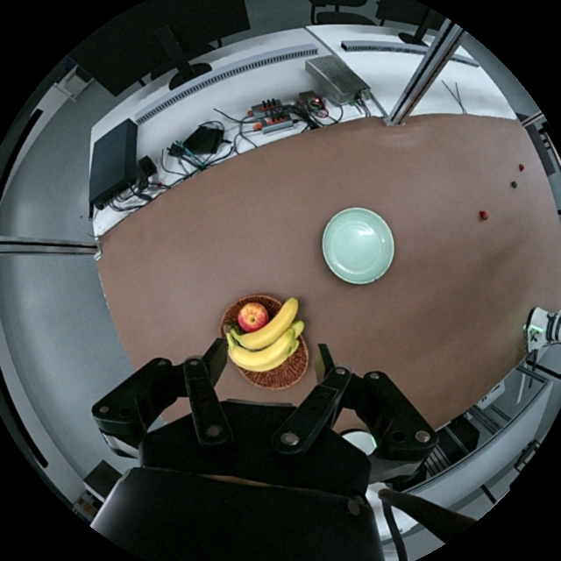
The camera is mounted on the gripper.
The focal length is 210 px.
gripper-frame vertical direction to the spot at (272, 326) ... Down.
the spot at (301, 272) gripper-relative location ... Right by 52 mm; up by 11 mm; forward by 415 mm.
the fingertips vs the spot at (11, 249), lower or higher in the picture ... Lower.
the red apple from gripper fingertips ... 353 mm.
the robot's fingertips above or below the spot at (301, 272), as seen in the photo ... Below.
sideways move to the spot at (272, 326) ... Left by 21 mm.
